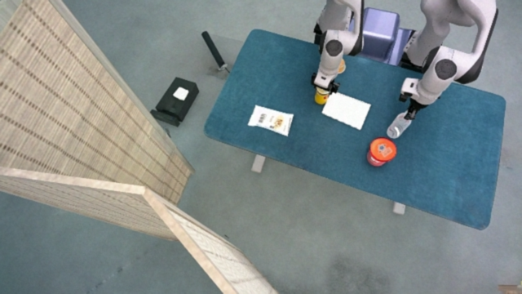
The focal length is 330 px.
real width of the black case at [166, 108] (meters):
0.2
real length of the black case at [166, 108] (meters):
0.3
camera range to the clear water bottle (meters):
1.4
